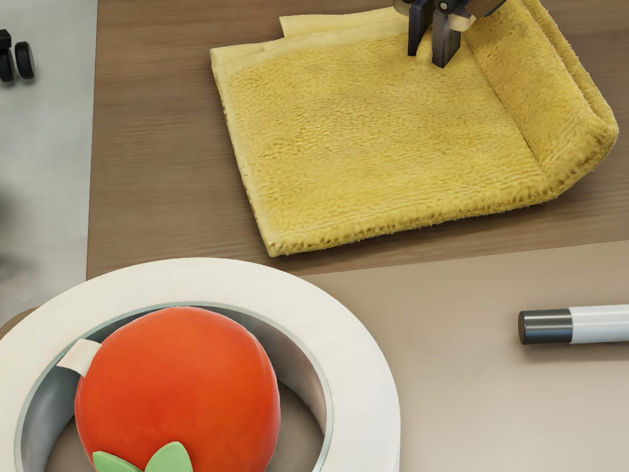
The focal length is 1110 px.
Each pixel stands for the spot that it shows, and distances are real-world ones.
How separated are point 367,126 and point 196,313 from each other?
30.7cm

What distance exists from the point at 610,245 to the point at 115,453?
6.81 inches

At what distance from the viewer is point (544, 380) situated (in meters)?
0.314

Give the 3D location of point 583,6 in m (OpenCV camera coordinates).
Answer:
(0.164, -0.140, 0.669)

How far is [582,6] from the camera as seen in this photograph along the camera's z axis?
670mm

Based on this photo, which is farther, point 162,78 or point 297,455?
point 162,78

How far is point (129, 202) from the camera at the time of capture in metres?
0.562

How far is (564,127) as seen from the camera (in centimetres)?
53.2

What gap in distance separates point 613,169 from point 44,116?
1.325m

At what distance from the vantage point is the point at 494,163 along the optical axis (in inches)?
21.24

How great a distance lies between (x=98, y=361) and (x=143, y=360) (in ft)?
0.050

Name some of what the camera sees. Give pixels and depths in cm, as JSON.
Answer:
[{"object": "red tomato toy", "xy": [219, 374], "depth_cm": 26.0}, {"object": "yellow towel", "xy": [318, 171], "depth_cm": 54.3}]

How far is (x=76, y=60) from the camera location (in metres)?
1.848

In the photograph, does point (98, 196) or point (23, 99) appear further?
point (23, 99)

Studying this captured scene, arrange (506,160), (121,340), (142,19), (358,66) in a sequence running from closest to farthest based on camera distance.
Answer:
(121,340)
(506,160)
(358,66)
(142,19)

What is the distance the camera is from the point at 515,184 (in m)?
0.533

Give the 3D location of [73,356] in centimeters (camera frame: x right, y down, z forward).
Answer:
(-5.9, 3.0, 27.4)

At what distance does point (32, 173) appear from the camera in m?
1.654
